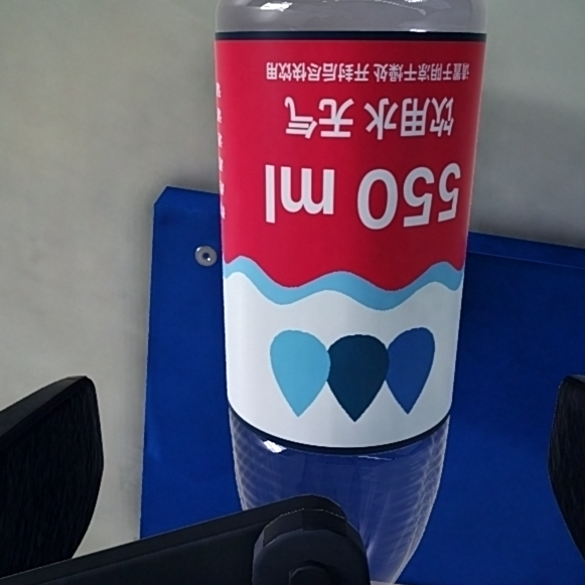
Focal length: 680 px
[INFO] offset from gripper axis to point (148, 95): left by 5.2 cm, then up by 5.7 cm
[INFO] point (148, 95) forward separation from the jaw tips along the tool axis: 10.5 cm
